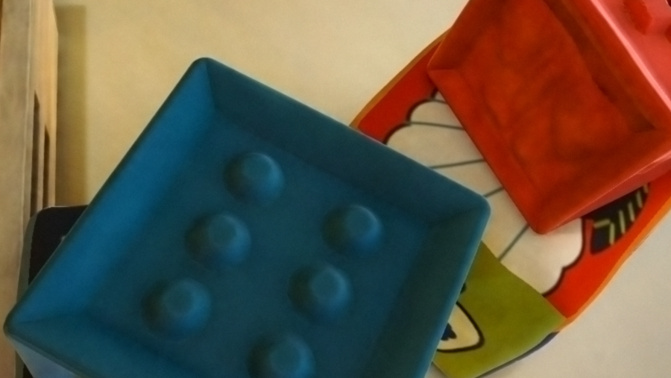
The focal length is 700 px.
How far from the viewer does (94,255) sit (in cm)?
9.8

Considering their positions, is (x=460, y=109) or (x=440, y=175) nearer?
(x=440, y=175)

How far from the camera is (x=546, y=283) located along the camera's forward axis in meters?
0.172

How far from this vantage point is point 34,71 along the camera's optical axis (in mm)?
206

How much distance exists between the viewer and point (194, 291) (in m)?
0.098

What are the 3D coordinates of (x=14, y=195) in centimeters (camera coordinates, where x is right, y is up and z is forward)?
(-8.5, -0.2, 18.0)

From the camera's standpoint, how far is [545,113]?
0.160 metres

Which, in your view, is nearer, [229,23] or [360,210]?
[360,210]

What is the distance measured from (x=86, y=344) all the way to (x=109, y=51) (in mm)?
199

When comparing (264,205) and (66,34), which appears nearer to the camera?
(264,205)

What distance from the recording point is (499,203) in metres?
0.178

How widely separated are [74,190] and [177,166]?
0.148 m

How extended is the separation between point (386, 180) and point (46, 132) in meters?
0.155

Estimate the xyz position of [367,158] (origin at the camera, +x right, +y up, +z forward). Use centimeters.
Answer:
(0.5, 0.5, 11.4)

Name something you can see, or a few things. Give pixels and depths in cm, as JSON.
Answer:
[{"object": "blue block", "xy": [329, 246], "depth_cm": 10.9}]

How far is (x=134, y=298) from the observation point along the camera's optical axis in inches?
3.89

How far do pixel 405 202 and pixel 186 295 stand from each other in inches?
1.51

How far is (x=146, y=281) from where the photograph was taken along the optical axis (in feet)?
0.329
